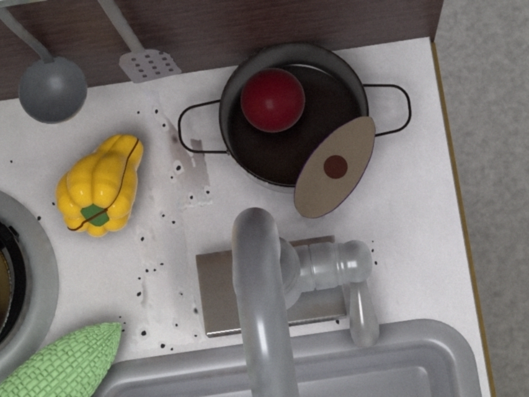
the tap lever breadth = 15 millimeters
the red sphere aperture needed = 38 millimeters
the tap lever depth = 757 millimeters
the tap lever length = 39 millimeters
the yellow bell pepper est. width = 44 millimeters
